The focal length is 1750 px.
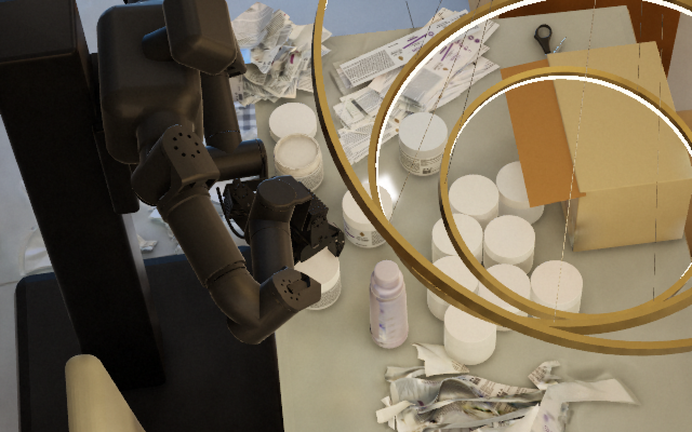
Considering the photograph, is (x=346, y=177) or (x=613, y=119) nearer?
(x=346, y=177)

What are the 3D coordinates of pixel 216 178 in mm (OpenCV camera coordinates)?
(-222, -64, 3009)

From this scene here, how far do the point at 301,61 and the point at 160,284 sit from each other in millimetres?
674

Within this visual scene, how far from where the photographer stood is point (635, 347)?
2.17 m

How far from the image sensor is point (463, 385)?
333.6cm

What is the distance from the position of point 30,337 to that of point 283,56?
90.0cm

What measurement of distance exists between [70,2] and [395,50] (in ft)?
3.21

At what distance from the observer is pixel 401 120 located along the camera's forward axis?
3741mm

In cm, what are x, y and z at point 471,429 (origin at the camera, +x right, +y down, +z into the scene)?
(23.8, 40.4, 330.7)

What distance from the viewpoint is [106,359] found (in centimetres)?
382.8

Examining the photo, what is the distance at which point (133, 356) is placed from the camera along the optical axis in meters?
3.84

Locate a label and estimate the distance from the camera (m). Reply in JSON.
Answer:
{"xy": [553, 407], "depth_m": 3.306}

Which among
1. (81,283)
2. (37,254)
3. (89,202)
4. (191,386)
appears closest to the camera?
(89,202)

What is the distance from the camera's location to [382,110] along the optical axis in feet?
8.47

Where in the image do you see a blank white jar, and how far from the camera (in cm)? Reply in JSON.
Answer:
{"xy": [468, 356], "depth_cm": 337.3}

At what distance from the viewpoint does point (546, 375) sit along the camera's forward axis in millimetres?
3371

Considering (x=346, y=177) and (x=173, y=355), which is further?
(x=173, y=355)

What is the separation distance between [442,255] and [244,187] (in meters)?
0.42

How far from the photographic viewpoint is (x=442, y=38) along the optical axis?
8.670 ft
